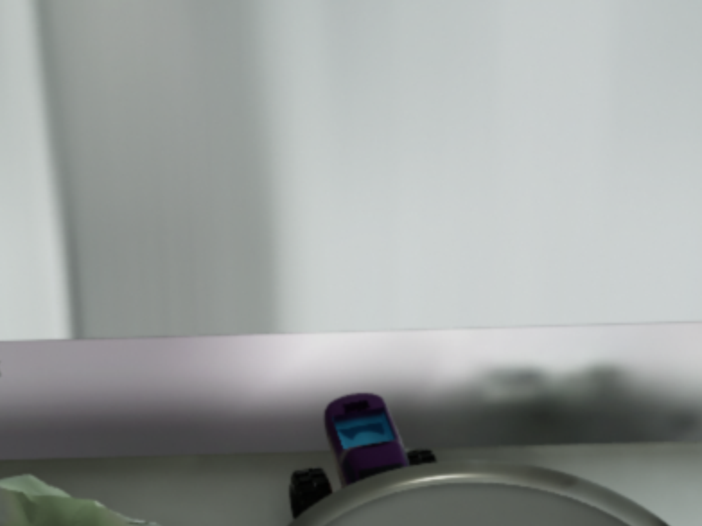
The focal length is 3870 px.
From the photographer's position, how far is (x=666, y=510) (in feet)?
4.62

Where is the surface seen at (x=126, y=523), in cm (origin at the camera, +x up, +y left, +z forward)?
(-9.0, 7.8, 133.6)

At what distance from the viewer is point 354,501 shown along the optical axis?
1.30 meters

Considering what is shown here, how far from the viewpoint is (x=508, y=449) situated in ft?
4.70

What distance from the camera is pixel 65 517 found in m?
1.32

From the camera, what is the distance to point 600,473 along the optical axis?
1424 mm

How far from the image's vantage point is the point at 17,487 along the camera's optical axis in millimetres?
1332

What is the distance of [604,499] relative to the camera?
1295 mm

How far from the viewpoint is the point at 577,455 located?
4.695 ft

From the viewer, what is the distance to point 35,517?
4.347ft

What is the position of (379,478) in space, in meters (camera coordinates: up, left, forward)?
(-0.073, -0.010, 1.302)
